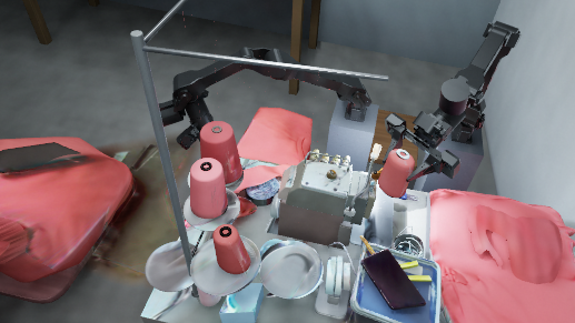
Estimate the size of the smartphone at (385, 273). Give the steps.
True size ≈ 14.1 cm
Edge pixels: (372, 255), (410, 308)
Size in the image = √((410 − 372)² + (308 − 255)²) = 65 px
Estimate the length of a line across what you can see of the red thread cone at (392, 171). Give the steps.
True size ≈ 5.8 cm
Edge pixels: (382, 168), (408, 177)
Size in the image = √((408 − 382)² + (177 − 168)²) = 28 px
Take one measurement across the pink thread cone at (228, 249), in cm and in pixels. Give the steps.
True size ≈ 6.6 cm
Edge pixels: (215, 256), (243, 243)
Size in the image = √((243 − 215)² + (256 − 243)²) = 31 px
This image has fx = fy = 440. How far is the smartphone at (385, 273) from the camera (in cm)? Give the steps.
Distance = focal length × true size / size in the image = 440 × 14.1 / 65 = 95.4 cm
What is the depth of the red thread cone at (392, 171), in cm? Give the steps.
Distance = focal length × true size / size in the image = 440 × 5.8 / 28 = 91.1 cm
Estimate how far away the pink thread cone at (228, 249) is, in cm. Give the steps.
Distance = focal length × true size / size in the image = 440 × 6.6 / 31 = 93.7 cm
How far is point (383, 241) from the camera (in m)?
1.101
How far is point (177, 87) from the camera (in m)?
1.131
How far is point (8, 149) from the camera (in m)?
1.550
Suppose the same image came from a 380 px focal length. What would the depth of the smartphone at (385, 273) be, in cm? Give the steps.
Distance = focal length × true size / size in the image = 380 × 14.1 / 65 = 82.4 cm
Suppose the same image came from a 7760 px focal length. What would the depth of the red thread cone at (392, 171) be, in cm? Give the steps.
Distance = focal length × true size / size in the image = 7760 × 5.8 / 28 = 1607.4 cm
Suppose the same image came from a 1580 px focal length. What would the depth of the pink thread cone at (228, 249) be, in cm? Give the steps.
Distance = focal length × true size / size in the image = 1580 × 6.6 / 31 = 336.4 cm
